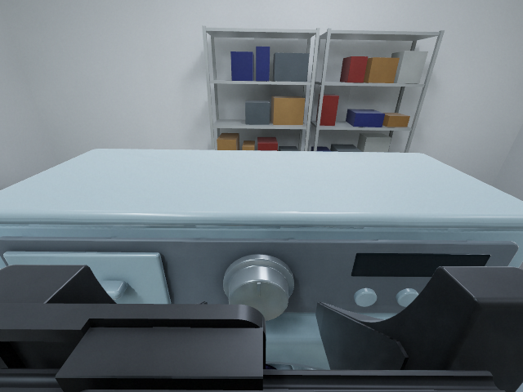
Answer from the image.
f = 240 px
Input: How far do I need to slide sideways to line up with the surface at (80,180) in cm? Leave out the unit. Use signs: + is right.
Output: -14
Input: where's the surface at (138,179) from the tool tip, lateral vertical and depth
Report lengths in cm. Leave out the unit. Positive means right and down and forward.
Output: -10, -6, 7
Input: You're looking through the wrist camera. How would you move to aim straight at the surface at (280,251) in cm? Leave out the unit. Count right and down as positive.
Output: 1, -3
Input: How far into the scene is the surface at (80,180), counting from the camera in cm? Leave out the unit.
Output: 19
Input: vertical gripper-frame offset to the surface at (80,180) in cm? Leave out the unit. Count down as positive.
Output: -6
